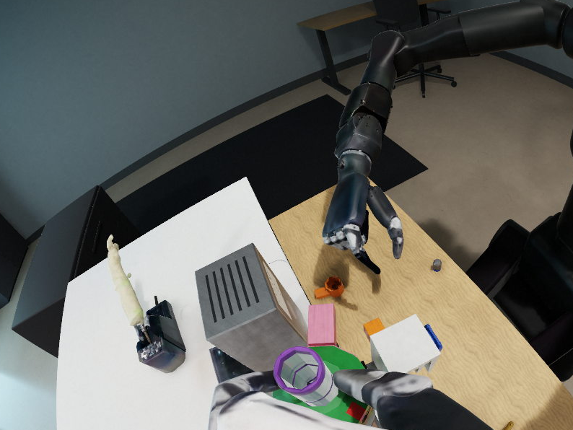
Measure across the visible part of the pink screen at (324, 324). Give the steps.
Physical size ~ 1.9 cm
Endpoints: (308, 324), (336, 324)
Apparent size = 336 - 308 = 28 px
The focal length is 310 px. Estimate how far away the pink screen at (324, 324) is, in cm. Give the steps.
Distance from the camera = focal length * physical size / apparent size = 310 * 1.9 / 28 = 21.0 cm
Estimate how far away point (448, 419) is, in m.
0.083
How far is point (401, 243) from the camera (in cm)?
43.0
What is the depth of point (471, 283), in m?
0.509
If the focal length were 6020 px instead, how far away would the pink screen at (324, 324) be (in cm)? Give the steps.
Distance from the camera = focal length * physical size / apparent size = 6020 * 1.9 / 28 = 408.5 cm
